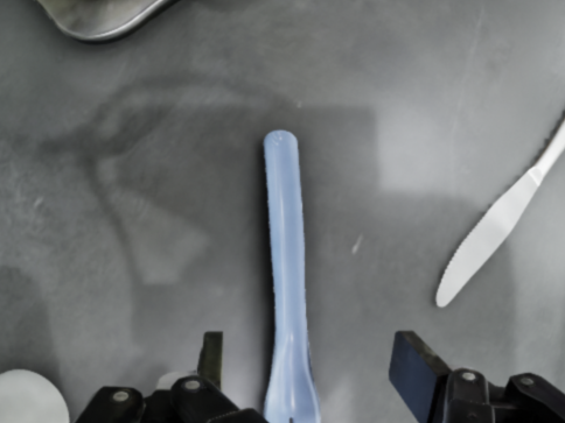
The blue utensil at (x=299, y=392) sits 0.20m from the camera.
From the viewpoint of this photo, the thin utensil at (x=515, y=197) is 0.24m away.
The surface at (x=271, y=166) lies at roughly 0.22m from the camera.
Seen from the camera, the surface at (x=557, y=196) lies at a depth of 0.25m.
The distance between the lens and the surface at (x=67, y=273) is 0.20m.
